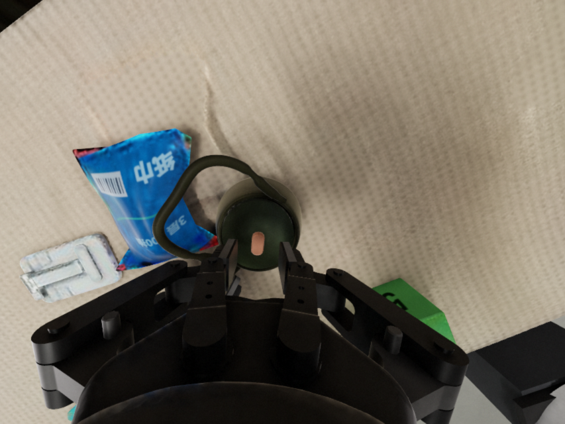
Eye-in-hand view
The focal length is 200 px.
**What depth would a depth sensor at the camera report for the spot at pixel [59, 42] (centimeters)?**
17.9

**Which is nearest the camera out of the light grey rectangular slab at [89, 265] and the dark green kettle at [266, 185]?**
dark green kettle

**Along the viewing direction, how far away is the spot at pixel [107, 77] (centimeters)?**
19.1

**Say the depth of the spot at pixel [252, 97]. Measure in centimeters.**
21.3

